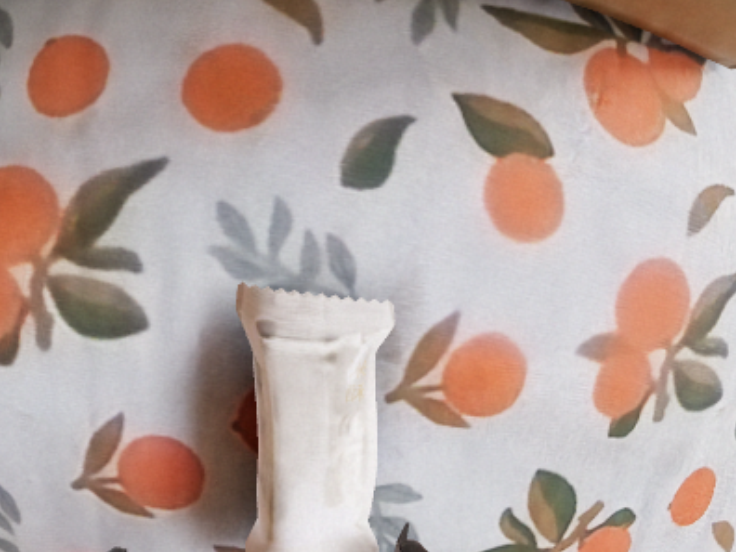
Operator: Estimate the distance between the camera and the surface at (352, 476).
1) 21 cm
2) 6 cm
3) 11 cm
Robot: 3)
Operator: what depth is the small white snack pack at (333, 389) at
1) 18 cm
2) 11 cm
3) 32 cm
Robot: 2)
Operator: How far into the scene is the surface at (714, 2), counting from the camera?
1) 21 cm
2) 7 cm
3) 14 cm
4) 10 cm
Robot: 4)
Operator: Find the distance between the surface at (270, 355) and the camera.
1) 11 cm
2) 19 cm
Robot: 1)
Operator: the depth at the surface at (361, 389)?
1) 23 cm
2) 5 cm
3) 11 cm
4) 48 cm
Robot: 3)
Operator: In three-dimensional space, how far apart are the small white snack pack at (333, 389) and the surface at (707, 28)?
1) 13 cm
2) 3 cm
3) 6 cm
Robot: 1)
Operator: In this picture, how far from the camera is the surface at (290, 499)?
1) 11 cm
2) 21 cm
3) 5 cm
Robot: 1)
